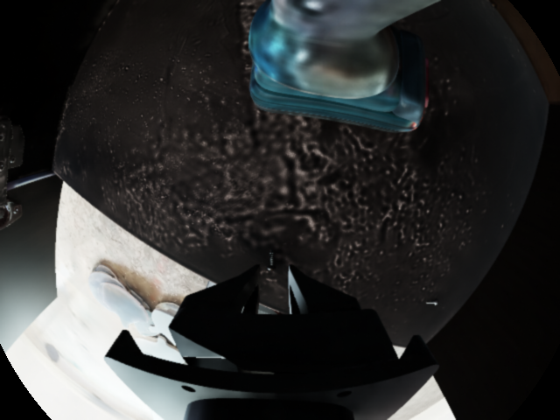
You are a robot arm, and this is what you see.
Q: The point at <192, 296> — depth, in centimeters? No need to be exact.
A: 7 cm.
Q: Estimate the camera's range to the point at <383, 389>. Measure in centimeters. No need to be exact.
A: 4 cm.
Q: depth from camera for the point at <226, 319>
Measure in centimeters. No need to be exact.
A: 6 cm.
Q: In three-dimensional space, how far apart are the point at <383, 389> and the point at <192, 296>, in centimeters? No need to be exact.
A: 7 cm.
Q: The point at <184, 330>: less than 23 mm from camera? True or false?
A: False.
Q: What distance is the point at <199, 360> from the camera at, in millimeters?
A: 65 mm.
